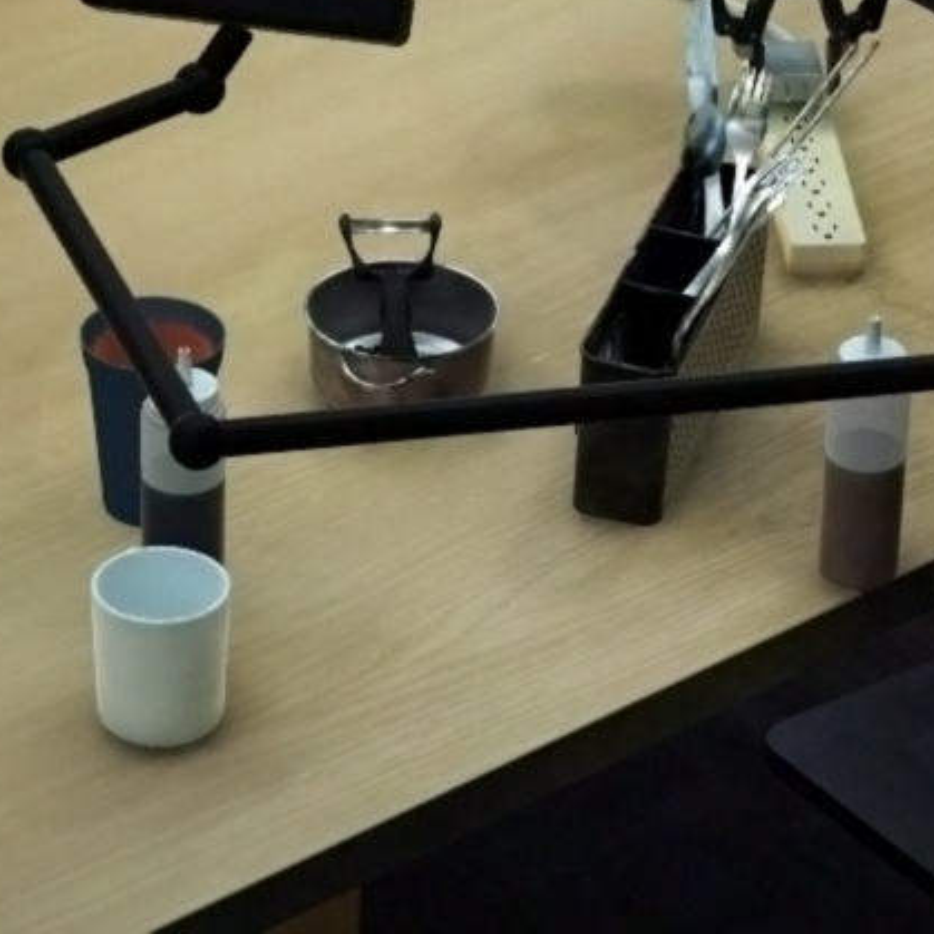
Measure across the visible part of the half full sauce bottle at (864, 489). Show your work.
Actual size: about 4.7 cm
Opposite edges: (822, 486), (902, 493)
Size in pixels = sqrt((902 - 822)^2 + (493 - 486)^2) = 80 px
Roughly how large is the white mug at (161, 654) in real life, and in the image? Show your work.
Actual size: about 11.4 cm
Opposite edges: (161, 546), (161, 746)
Size in pixels = 746 - 546 = 200 px
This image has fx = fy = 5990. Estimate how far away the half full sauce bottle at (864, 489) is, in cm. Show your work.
Distance = focal length * actual size / size in pixels = 5990 * 4.7 / 80 = 351.9 cm
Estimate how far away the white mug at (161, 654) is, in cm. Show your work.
Distance = focal length * actual size / size in pixels = 5990 * 11.4 / 200 = 341.4 cm
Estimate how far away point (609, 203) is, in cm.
393.2
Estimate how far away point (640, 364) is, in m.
3.65
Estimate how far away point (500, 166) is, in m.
3.97
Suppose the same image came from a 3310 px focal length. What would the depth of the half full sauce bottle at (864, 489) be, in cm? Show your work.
Distance = focal length * actual size / size in pixels = 3310 * 4.7 / 80 = 194.5 cm
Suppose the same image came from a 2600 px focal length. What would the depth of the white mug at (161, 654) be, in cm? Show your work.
Distance = focal length * actual size / size in pixels = 2600 * 11.4 / 200 = 148.2 cm
